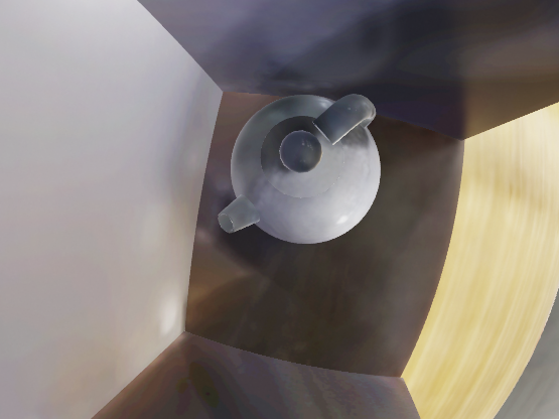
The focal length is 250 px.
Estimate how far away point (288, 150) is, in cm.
13.1
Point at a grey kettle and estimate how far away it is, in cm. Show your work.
Pixel: (269, 215)
Endpoints: (231, 153), (379, 177)
Apparent size = sqrt((379 - 231)**2 + (177 - 153)**2) = 150 px
Physical size ~ 10.9 cm
Depth = focal length * physical size / apparent size = 250 * 10.9 / 150 = 18.2 cm
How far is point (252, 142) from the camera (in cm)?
16.3
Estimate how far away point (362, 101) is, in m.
0.126
